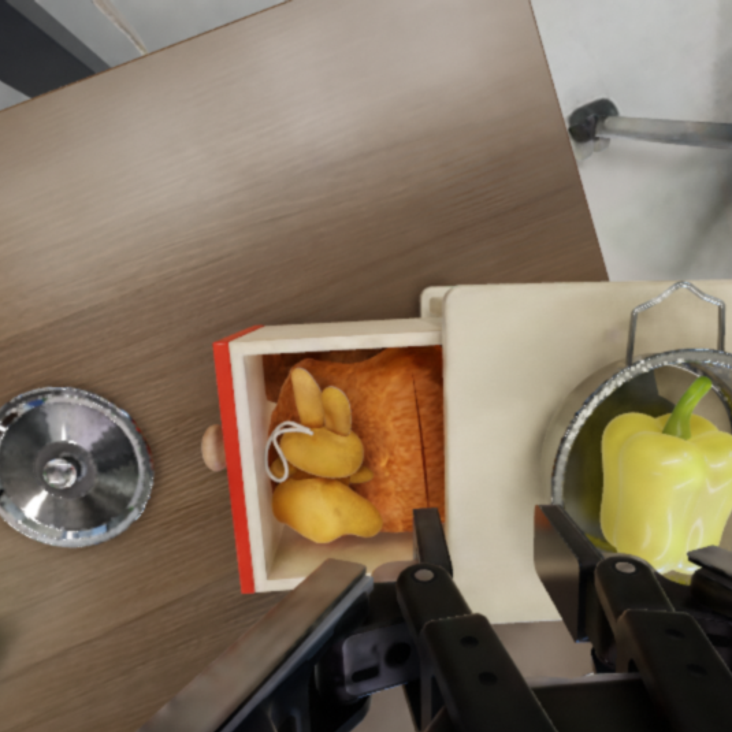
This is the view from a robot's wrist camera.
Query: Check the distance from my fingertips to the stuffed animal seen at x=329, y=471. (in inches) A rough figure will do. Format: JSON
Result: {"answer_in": 4}
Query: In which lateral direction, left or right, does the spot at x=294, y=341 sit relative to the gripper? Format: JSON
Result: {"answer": "left"}
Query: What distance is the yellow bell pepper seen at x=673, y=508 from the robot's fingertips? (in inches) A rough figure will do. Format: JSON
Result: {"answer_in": 3}
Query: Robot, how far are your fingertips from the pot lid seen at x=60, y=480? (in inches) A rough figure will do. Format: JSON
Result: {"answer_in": 10}
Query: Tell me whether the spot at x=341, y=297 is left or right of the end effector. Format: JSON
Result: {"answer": "left"}
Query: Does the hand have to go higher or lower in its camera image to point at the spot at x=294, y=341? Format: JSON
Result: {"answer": "up"}
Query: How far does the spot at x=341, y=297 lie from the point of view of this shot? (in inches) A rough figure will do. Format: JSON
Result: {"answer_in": 13}
